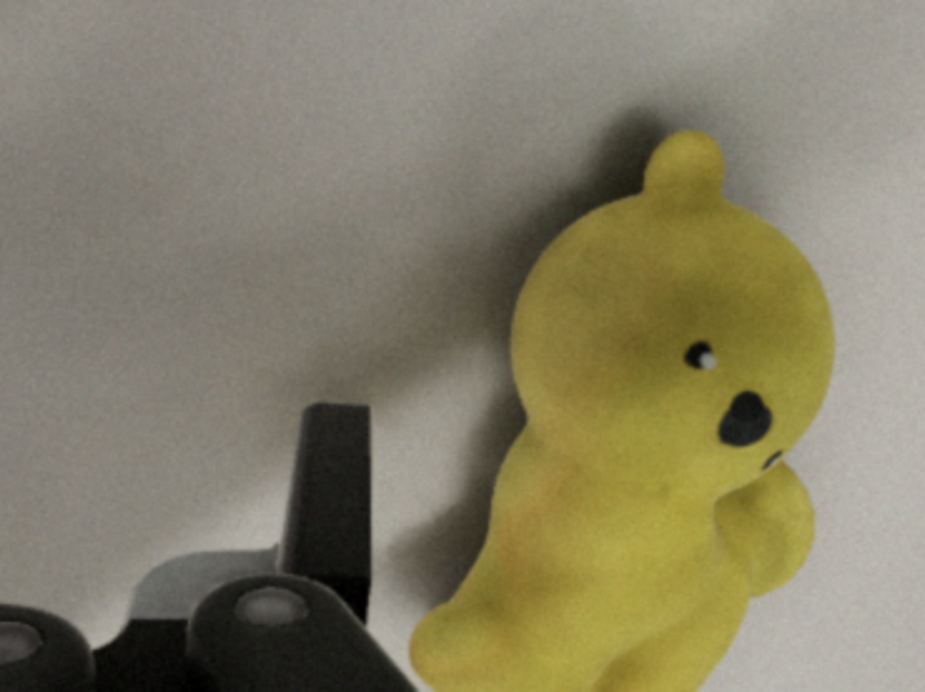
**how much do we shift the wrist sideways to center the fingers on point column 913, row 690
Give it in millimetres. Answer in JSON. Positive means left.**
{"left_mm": -76}

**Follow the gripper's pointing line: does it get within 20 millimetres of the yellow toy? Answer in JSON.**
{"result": false}

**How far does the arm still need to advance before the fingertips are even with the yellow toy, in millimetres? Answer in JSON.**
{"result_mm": 48}

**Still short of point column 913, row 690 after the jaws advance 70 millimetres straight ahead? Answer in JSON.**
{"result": true}

